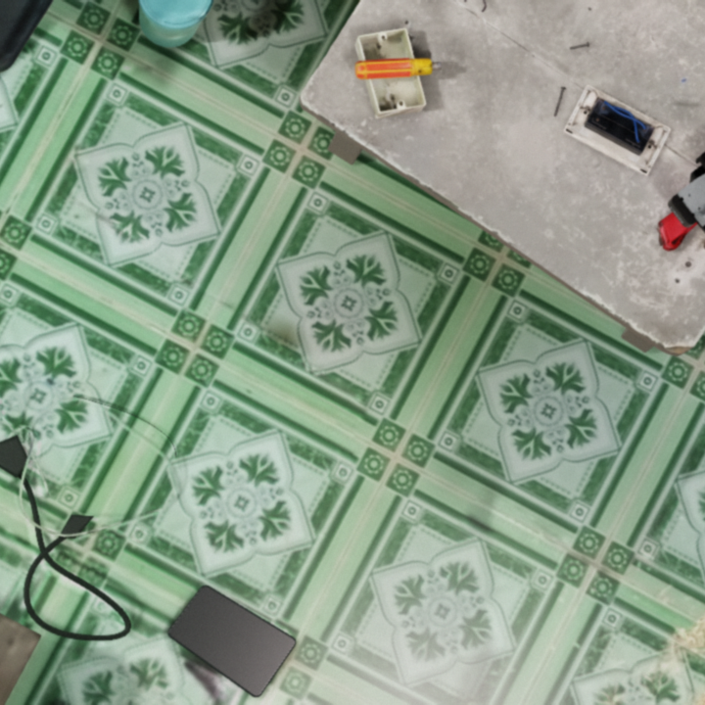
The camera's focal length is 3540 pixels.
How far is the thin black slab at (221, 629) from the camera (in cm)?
462.4
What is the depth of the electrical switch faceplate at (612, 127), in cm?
438.8
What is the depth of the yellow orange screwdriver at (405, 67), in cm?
443.5
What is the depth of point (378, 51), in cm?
441.2
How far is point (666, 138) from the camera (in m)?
4.438
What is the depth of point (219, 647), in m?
4.599
